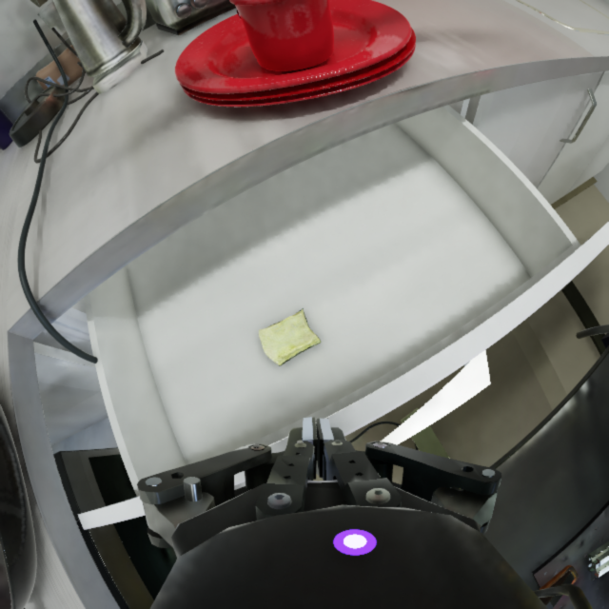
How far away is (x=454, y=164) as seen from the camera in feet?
1.300

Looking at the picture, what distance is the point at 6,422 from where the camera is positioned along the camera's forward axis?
181mm

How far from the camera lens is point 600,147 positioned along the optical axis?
672 mm

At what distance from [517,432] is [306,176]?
106.0cm

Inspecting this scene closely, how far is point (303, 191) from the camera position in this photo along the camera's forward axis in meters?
0.455

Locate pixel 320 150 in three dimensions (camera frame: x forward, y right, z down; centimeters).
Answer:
(26.3, 1.4, -14.2)

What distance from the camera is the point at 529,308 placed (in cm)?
19.6

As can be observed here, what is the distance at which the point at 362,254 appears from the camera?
40.7 centimetres

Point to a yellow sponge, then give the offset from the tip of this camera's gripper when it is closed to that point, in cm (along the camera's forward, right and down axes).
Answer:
[297,334], offset (20.0, -1.5, -3.8)

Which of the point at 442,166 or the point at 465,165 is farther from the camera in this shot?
the point at 442,166

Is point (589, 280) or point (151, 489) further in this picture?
point (589, 280)

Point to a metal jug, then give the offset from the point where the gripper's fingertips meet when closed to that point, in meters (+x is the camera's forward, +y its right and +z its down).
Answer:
(112, 42), offset (0.139, -0.318, -0.500)

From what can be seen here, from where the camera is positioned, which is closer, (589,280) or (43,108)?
(43,108)

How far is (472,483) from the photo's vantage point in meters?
0.082

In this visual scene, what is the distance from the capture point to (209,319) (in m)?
0.416

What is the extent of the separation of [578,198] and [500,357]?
101.4 centimetres

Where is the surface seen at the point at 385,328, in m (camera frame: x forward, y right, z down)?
(0.372, 0.099, 0.030)

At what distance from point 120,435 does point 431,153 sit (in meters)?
0.580

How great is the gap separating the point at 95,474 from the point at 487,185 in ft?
2.176
